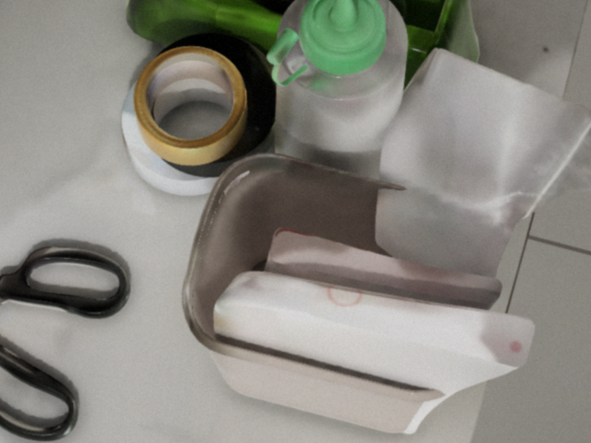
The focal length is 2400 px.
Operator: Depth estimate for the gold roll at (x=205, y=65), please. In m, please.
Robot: 1.39 m.
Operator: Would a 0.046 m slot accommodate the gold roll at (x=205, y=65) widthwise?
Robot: Nope.
